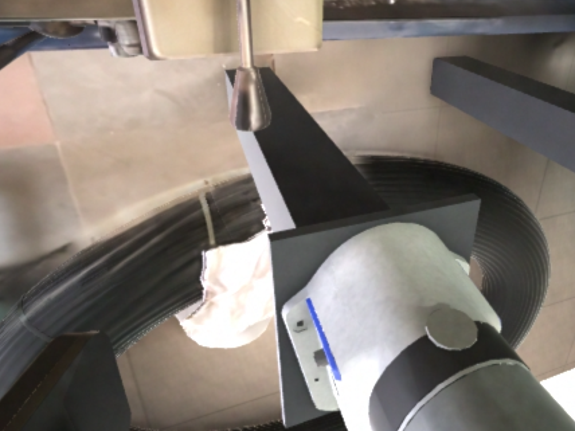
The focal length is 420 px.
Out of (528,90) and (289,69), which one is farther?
(289,69)

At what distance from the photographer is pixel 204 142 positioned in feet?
3.888

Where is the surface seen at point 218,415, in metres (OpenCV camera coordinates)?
(-0.236, 0.741, 1.776)

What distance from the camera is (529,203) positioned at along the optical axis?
160.6 cm

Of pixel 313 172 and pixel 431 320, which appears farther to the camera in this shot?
pixel 313 172

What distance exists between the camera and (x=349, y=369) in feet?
1.023

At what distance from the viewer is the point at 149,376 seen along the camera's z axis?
158.4cm

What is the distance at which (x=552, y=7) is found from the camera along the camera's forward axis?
62.5 cm

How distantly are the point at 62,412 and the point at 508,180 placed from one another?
1708 mm

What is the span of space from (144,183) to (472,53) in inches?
40.91

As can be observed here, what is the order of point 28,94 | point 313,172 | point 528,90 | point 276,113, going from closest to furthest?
1. point 313,172
2. point 276,113
3. point 528,90
4. point 28,94

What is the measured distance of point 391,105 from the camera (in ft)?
4.070

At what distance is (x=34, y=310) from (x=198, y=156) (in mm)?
506

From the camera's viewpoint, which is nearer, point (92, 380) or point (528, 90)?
point (92, 380)

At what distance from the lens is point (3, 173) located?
1126 millimetres

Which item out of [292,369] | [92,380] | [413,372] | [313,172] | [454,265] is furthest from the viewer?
[313,172]

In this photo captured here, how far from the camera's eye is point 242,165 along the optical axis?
4.083 feet

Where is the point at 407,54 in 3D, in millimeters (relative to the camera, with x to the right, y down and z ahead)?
(359, -480, 1163)

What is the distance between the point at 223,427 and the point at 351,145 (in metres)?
1.235

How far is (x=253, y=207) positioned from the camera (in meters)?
1.106

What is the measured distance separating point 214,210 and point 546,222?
4.676 ft

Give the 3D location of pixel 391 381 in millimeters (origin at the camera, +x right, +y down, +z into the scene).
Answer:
(70, 106, 281)

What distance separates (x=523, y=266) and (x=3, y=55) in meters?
1.571
